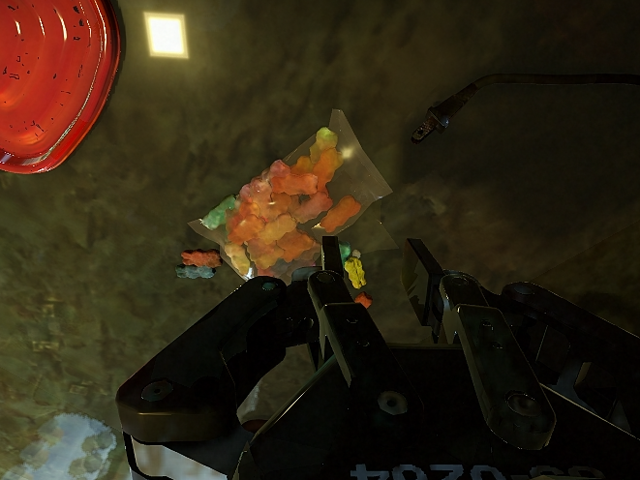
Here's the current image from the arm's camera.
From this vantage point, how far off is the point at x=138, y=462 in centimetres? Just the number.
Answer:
7.9
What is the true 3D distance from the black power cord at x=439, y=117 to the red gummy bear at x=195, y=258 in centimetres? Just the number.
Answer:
20.2
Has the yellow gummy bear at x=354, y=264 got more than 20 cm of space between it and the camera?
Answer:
Yes
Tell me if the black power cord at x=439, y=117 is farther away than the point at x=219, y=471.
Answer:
Yes
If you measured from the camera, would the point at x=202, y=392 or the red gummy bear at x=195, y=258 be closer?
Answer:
point at x=202, y=392
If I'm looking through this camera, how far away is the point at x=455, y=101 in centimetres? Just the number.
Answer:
22.4
